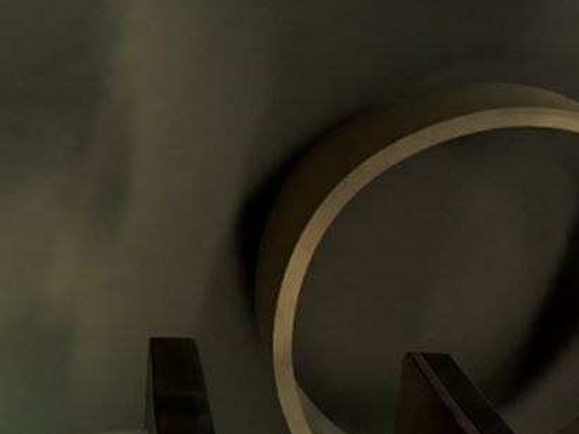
Question: How far should the end effector advance along its axis to be level with the surface at (554, 64) (cm)? A rough figure will do. Reply in plain English.
Answer: Ignoring sideways offset, the surface at (554, 64) is ahead of the fingertips along the tool axis by 6 centimetres.

Question: Looking at the image, how far left or right of the fingertips is the surface at (554, 64) (cm)? A rough figure will do. Reply in plain English.
Answer: Seen from the wrist camera, the surface at (554, 64) is offset from the fingertips by 6 centimetres to the right.

Question: How far do I shift left or right to line up with the surface at (576, 11) (cm)? A rough figure will do. Reply in plain English.
Answer: Laterally, the surface at (576, 11) lies away from the gripper tips by 6 centimetres to the right.

Question: From the tips of the fingers, how far forward along the approach axis is the surface at (576, 11) (cm)? A rough figure will do. Reply in plain English.
Answer: The axial distance from the jaws to the surface at (576, 11) is 6 centimetres.

